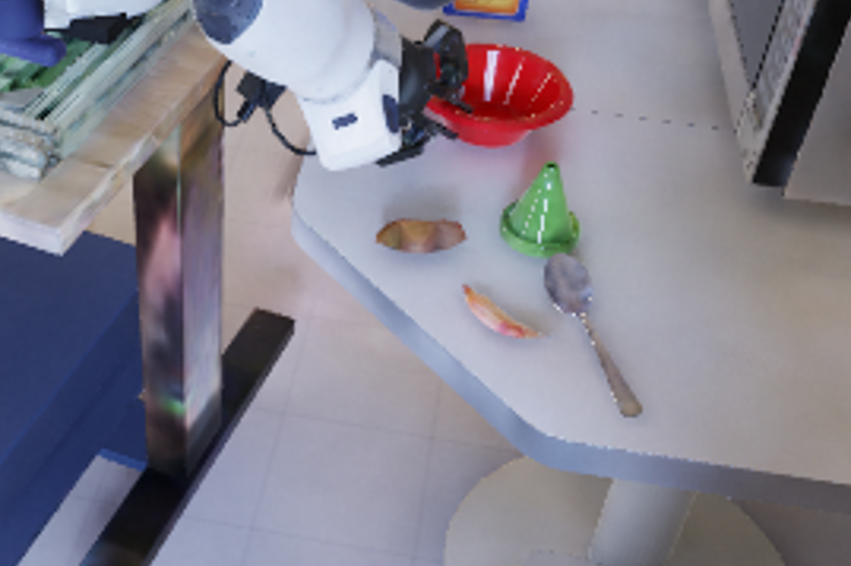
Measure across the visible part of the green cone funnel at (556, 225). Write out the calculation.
Physical size ≈ 6.3 cm
Opposite edges: (524, 196), (578, 246)
Size in pixels = √((578 - 524)² + (246 - 196)²) = 74 px
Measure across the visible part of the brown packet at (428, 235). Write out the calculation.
Physical size ≈ 7.3 cm
Opposite edges: (377, 235), (465, 235)
Size in pixels = 465 - 377 = 88 px
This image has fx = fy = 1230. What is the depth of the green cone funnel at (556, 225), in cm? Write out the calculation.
Depth = focal length · physical size / size in pixels = 1230 · 6.3 / 74 = 104.7 cm
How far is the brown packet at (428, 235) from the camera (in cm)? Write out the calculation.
Depth = focal length · physical size / size in pixels = 1230 · 7.3 / 88 = 102.0 cm
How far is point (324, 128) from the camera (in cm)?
95.8
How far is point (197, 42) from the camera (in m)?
1.250
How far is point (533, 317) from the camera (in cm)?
97.5
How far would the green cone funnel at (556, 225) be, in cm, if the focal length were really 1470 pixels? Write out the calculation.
Depth = focal length · physical size / size in pixels = 1470 · 6.3 / 74 = 125.1 cm
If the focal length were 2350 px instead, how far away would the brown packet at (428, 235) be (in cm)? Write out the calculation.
Depth = focal length · physical size / size in pixels = 2350 · 7.3 / 88 = 194.9 cm
